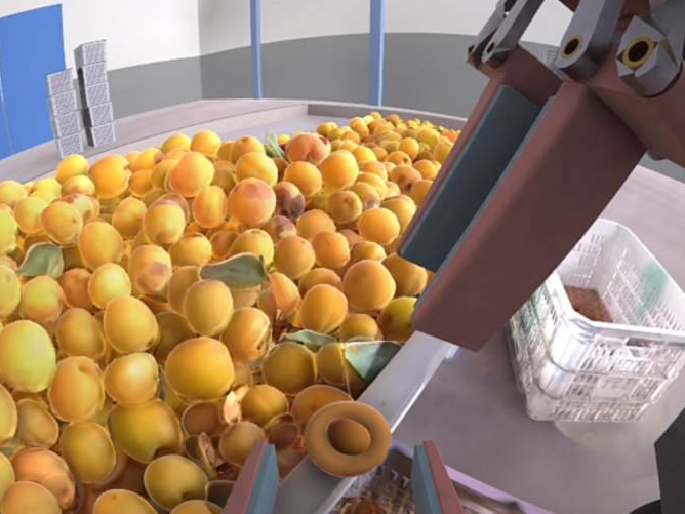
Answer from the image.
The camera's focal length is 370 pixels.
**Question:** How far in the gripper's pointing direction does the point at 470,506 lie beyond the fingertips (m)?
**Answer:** 0.142 m

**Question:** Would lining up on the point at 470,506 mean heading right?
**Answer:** Yes

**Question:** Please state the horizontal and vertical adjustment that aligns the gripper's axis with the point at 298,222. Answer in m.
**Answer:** 0.042 m to the left / 0.068 m up

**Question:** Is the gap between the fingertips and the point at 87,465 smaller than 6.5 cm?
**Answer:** No

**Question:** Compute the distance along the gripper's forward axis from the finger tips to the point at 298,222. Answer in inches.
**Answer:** 8.1 in

